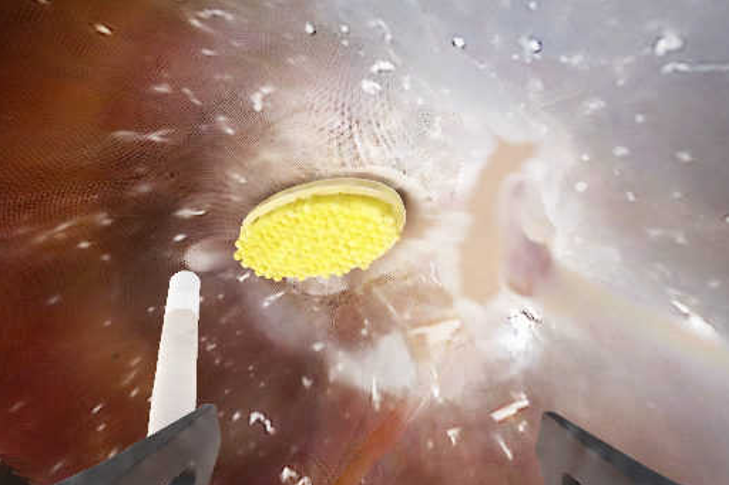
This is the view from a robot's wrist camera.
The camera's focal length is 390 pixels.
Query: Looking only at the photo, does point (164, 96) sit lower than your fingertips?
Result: no
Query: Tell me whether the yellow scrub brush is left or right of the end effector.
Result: left
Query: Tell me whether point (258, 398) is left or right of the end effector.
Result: left
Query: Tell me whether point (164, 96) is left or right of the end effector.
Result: left
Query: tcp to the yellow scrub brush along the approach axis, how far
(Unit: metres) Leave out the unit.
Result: 0.161
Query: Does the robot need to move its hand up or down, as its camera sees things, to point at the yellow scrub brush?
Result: up
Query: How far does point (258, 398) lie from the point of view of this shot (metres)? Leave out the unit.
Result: 0.354
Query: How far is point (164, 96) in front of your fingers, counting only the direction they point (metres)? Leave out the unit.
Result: 0.148
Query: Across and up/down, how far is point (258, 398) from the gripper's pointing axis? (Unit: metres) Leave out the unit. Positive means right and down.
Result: -0.109, 0.159
